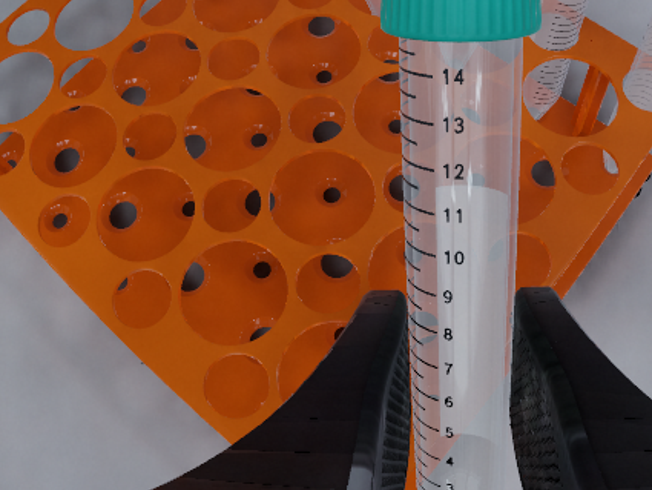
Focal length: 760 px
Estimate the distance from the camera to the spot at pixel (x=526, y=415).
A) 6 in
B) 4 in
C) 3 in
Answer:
B
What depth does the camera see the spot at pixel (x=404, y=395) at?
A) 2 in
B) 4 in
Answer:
B
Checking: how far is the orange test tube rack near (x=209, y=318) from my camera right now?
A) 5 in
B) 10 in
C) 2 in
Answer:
B
